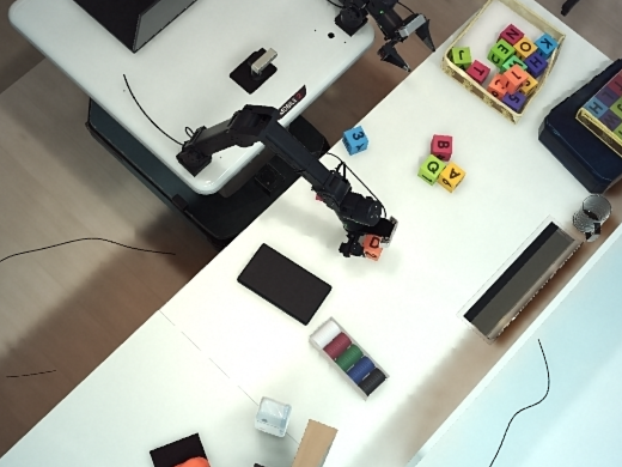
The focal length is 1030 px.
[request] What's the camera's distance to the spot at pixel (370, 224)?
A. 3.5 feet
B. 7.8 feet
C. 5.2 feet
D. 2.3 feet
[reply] B. 7.8 feet
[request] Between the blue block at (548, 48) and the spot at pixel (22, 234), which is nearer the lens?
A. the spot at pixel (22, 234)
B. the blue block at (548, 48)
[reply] B. the blue block at (548, 48)
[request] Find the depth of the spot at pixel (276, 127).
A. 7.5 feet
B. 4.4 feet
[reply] A. 7.5 feet
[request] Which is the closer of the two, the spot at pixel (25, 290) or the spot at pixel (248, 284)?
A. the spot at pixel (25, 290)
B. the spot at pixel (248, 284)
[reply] B. the spot at pixel (248, 284)
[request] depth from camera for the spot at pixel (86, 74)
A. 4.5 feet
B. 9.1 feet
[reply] B. 9.1 feet
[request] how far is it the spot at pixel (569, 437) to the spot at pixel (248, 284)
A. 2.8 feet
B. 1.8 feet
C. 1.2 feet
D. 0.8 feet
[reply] A. 2.8 feet
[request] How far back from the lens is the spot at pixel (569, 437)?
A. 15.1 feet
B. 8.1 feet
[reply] B. 8.1 feet
